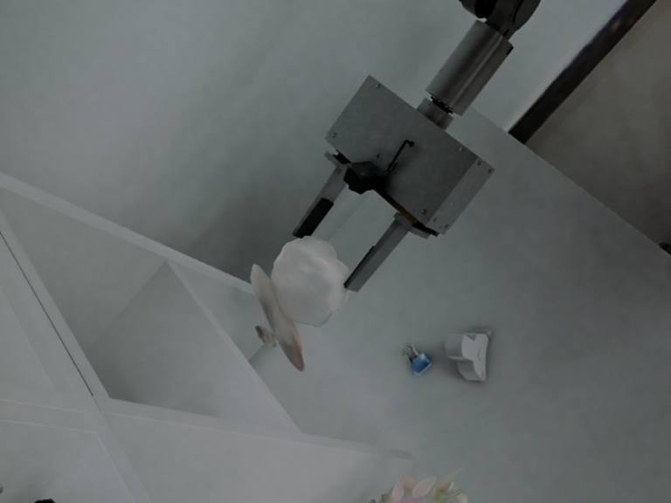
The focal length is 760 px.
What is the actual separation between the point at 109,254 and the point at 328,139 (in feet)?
0.842

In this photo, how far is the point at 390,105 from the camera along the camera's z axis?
2.548 feet

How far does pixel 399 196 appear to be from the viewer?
29.54 inches

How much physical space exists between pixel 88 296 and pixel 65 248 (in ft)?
0.253

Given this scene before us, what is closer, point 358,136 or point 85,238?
point 85,238

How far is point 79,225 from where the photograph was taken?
718 millimetres

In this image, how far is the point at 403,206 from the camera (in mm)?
746

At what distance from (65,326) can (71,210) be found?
0.222 meters

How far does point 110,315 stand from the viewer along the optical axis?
823 mm

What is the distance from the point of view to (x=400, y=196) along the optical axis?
75.0 centimetres

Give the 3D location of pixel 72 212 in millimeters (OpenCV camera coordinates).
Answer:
(-248, -37, 718)

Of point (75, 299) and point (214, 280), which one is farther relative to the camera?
point (214, 280)

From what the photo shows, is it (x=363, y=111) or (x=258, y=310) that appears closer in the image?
(x=363, y=111)

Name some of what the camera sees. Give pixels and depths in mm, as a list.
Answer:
- blue binder clip (417, 370): 911 mm
- white lumpy disc (301, 301): 805 mm
- light grey angular block (467, 345): 828 mm

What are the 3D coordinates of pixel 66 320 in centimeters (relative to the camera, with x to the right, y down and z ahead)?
(-27.9, 7.2, 78.8)

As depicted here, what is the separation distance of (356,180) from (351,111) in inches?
3.79

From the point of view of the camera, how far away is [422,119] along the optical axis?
753mm

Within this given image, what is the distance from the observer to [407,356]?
0.915 metres
